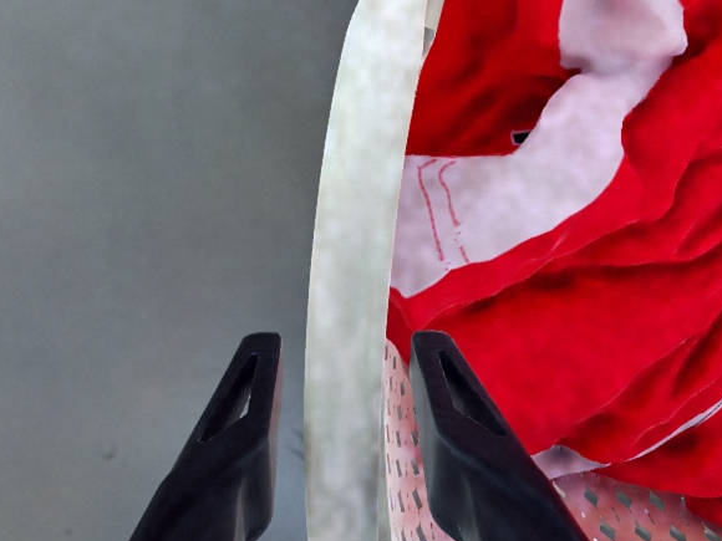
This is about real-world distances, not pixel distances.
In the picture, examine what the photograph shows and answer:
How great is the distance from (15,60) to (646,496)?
0.278 metres

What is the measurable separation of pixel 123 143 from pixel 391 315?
0.384ft

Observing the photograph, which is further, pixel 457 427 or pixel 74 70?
pixel 74 70

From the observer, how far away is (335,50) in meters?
0.227

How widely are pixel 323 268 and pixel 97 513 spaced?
249 millimetres

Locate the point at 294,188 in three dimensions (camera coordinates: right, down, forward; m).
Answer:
(-0.025, -0.031, 0.239)

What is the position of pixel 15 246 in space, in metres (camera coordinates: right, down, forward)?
(-0.133, -0.009, 0.238)

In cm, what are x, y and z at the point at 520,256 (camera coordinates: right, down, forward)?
(3.6, -0.3, 14.4)

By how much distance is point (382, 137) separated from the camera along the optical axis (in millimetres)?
73

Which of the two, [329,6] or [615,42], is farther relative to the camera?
[329,6]

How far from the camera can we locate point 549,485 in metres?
0.068

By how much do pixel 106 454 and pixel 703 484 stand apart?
226 millimetres

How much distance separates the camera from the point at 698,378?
7.17 inches

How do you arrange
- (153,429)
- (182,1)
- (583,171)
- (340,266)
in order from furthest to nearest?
(153,429)
(182,1)
(583,171)
(340,266)

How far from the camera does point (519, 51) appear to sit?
16.4 cm

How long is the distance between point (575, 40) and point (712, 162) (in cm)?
4.4

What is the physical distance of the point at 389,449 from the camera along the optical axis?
183mm

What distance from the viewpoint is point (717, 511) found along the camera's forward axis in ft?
0.744

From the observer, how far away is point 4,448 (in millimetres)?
260

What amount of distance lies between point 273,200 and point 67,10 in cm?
9.7

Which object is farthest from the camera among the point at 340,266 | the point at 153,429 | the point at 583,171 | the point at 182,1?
the point at 153,429

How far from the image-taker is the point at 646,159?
150 millimetres

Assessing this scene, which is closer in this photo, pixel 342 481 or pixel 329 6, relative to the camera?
pixel 342 481
